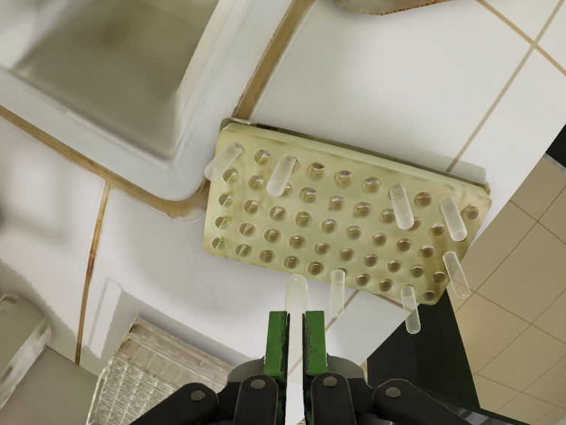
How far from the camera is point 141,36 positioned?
44.5 cm

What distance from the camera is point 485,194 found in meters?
0.272

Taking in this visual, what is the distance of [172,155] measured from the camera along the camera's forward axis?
333 millimetres

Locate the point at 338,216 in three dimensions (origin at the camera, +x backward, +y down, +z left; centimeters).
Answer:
(-29.6, 0.3, -4.3)

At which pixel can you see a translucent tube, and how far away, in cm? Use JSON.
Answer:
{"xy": [280, 178], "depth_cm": 24.0}

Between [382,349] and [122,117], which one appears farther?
[382,349]

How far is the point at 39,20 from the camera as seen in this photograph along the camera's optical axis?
14.98 inches

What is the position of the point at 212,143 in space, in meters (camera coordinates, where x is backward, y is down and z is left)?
(-0.311, -0.056, 0.059)

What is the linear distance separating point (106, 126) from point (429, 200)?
28.9 cm

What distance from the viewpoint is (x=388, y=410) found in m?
0.097

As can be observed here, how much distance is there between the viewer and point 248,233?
1.055 ft

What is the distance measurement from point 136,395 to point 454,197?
1.270ft

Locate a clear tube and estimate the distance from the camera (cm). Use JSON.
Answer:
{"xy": [400, 201], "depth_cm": 24.8}

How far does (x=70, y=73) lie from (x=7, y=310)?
1.044ft

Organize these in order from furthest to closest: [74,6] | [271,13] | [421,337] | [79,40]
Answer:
1. [421,337]
2. [74,6]
3. [79,40]
4. [271,13]

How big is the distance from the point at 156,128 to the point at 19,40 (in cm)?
22.6

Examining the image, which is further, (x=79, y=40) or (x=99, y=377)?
(x=79, y=40)

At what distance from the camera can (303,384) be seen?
114 millimetres

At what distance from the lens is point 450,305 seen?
74.8cm
